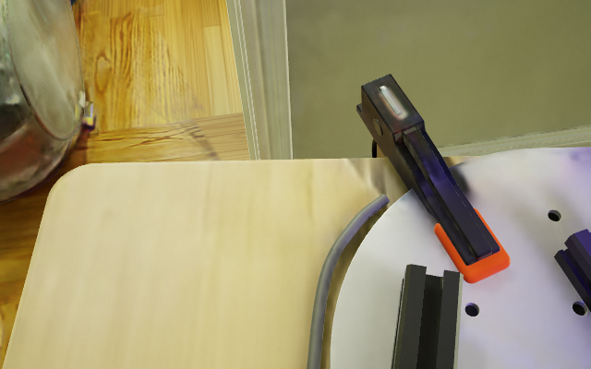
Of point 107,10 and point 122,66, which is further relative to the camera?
point 107,10

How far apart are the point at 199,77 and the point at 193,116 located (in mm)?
126

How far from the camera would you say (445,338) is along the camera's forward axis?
0.646 ft

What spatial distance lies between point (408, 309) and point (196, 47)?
57.33 inches

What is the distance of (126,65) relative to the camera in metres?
1.540

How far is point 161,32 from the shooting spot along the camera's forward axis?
1.602 m

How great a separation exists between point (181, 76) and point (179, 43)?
0.383 ft

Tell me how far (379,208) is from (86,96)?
4.511ft

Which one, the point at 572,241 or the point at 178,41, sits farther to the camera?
the point at 178,41

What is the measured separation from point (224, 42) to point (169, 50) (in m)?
0.147

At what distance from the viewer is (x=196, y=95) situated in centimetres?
147.9

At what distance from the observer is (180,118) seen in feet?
4.725

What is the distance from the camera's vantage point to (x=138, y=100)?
4.839ft

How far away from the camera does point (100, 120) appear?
1443 millimetres

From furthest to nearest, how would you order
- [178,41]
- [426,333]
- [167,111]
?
1. [178,41]
2. [167,111]
3. [426,333]

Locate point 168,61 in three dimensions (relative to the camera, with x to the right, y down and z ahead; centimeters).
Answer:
(-33.0, -32.1, 154.4)

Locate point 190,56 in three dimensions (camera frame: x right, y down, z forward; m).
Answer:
(-0.274, -0.334, 1.551)

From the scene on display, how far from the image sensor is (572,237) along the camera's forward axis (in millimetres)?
217

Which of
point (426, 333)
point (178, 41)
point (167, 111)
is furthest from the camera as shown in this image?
point (178, 41)

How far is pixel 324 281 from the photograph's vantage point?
0.232 meters

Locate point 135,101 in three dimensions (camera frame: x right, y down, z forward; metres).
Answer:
(-0.397, -0.205, 1.472)

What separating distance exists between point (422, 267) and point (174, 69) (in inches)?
55.19
